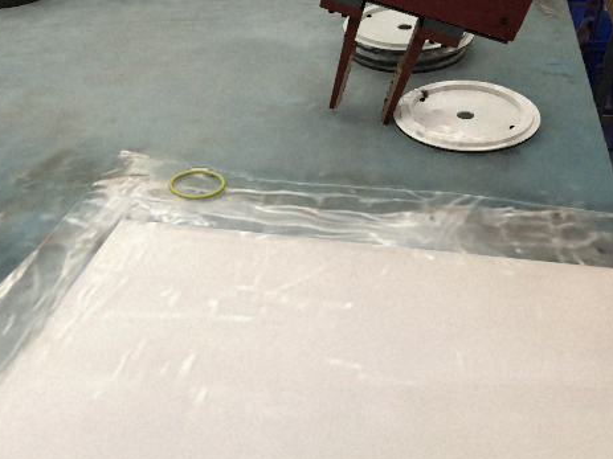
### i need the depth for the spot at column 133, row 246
about 36.7 centimeters

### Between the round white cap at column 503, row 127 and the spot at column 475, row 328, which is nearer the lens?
the spot at column 475, row 328

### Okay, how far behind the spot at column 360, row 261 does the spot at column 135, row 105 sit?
about 15.4 centimeters

